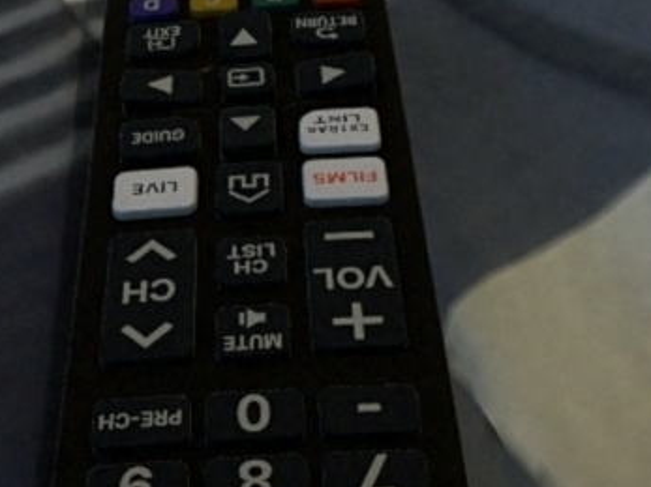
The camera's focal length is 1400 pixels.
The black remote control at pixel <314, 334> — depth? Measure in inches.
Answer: About 6.1 inches
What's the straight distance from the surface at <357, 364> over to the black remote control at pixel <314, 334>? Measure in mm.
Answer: About 6 millimeters
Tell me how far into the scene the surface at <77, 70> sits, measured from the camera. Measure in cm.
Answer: About 21.9 centimeters
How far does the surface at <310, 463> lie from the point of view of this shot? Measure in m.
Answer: About 0.143 meters
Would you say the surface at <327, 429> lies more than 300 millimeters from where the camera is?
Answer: Nope
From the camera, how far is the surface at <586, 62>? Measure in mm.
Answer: About 244 millimeters
